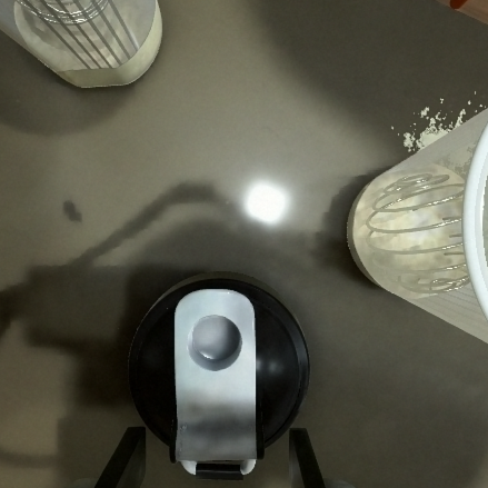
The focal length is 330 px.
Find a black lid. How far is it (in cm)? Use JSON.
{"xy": [248, 384], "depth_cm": 13.6}
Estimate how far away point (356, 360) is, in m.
0.185
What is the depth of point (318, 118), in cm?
18.5
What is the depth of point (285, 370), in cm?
15.6
